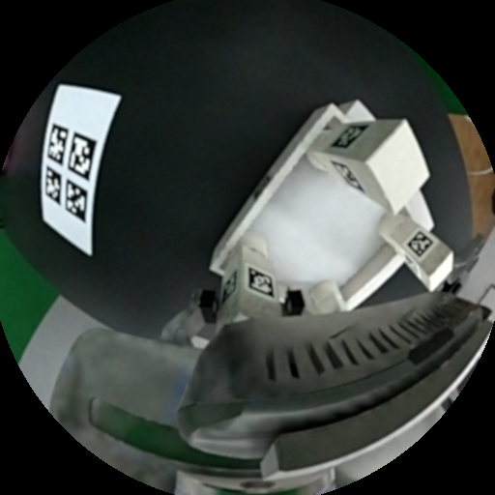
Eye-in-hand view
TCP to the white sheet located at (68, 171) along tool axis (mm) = 70
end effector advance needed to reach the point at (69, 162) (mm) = 70
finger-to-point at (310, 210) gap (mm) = 91
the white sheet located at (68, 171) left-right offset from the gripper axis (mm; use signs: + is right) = -220
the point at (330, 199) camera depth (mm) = 143
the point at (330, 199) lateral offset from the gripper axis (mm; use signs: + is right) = 71
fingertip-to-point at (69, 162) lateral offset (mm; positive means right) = -214
